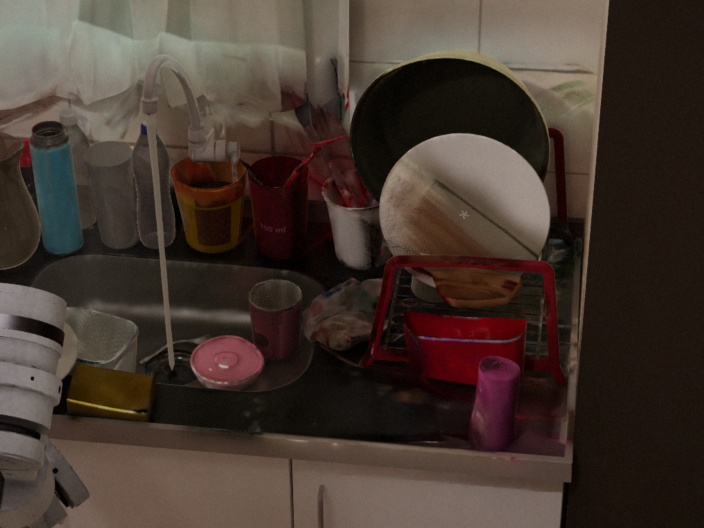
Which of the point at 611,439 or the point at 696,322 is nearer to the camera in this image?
the point at 696,322

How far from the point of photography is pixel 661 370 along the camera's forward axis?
7.367 ft

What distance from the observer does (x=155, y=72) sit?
2728mm

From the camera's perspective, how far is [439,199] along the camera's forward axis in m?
2.659

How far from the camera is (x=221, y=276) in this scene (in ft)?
9.904

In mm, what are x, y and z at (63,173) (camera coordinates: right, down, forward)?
(-445, -139, 2953)

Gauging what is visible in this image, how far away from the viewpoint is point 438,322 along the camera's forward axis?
2.719 metres

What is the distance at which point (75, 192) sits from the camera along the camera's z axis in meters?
2.996

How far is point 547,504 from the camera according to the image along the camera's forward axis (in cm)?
271.1

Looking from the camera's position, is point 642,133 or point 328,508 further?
point 328,508

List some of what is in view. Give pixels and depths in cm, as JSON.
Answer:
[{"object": "pink cup", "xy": [489, 419], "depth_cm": 261.2}, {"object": "light blue thermos", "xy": [63, 207], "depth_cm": 298.3}, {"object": "frosted plastic cup", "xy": [117, 195], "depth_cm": 297.9}, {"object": "flat plate", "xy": [492, 185], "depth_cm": 263.7}]

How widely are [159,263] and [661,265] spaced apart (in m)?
1.058

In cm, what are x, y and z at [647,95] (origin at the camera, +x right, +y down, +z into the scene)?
(33.5, -19.0, 216.7)

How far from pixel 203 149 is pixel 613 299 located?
2.700 feet

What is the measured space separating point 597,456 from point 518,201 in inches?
14.51

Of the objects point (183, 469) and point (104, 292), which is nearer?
point (183, 469)

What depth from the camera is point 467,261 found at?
2647 mm

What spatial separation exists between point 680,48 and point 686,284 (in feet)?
0.875
